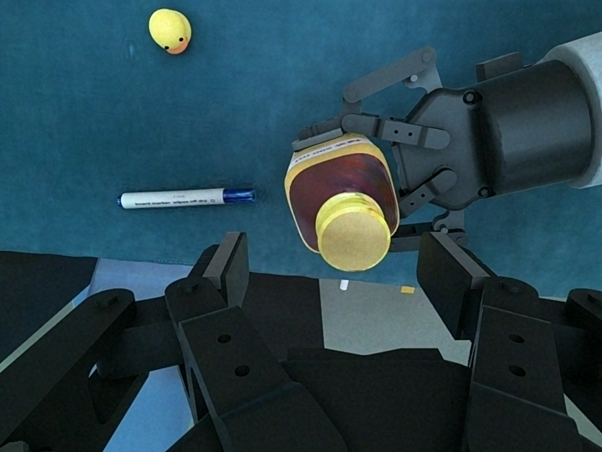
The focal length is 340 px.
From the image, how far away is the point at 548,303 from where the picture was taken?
9.1 cm

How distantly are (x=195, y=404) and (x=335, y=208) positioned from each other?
0.096 meters

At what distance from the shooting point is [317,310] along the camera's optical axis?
60.7 cm

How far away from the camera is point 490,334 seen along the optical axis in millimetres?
64

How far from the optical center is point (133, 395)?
0.277 ft

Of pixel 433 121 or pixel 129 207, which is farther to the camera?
pixel 129 207

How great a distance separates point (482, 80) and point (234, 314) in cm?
28.5

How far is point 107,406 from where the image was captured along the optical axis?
7.8cm

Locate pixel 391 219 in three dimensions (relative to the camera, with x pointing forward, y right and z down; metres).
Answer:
(0.183, 0.048, -0.003)

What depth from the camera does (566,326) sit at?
0.082m

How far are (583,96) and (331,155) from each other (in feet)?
0.444

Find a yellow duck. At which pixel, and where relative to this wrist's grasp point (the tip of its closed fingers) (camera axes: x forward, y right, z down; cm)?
(175, 27), offset (15.8, -12.1, -18.1)

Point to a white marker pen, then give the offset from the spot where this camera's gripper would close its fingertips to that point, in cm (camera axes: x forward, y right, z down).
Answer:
(184,200), offset (22.8, -13.7, -3.8)

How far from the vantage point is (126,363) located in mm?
84

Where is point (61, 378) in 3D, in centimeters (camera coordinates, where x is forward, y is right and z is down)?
(6.0, -4.2, 2.7)

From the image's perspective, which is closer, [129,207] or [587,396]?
[587,396]

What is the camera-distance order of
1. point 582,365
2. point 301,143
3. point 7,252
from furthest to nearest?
point 7,252 > point 301,143 > point 582,365

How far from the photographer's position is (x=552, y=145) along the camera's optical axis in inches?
7.36

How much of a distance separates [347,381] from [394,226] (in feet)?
0.466
